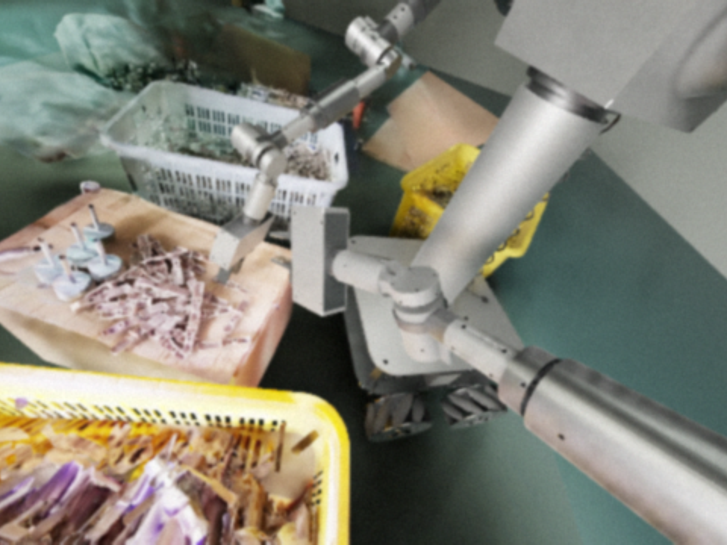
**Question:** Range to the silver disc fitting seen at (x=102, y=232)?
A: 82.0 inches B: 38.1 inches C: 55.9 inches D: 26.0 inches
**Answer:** D

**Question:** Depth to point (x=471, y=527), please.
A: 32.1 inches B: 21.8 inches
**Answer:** A

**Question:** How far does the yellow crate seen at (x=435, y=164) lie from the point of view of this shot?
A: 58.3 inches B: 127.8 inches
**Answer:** A

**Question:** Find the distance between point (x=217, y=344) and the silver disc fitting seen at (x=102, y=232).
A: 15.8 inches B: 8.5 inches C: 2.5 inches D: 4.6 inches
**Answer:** A

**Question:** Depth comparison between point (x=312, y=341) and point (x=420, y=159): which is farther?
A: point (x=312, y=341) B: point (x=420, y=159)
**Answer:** B

